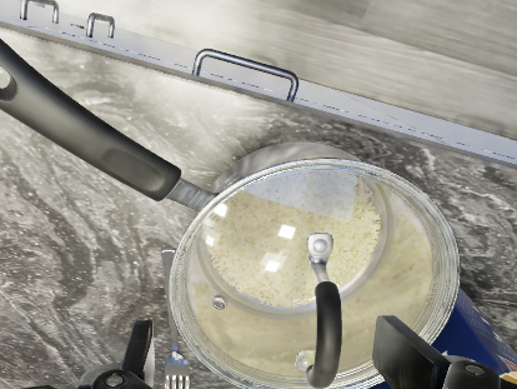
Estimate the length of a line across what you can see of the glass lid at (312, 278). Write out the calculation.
Physical size: about 16.6 cm
Edges: (176, 278), (450, 278)
Apparent size = 450 - 176 = 274 px
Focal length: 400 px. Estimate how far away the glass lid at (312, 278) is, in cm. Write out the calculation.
Depth = focal length * physical size / apparent size = 400 * 16.6 / 274 = 24.2 cm
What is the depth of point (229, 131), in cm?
30.5
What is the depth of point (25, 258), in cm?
36.5
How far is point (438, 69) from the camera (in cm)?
105.8
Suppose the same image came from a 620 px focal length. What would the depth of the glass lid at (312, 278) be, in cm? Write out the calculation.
Depth = focal length * physical size / apparent size = 620 * 16.6 / 274 = 37.6 cm
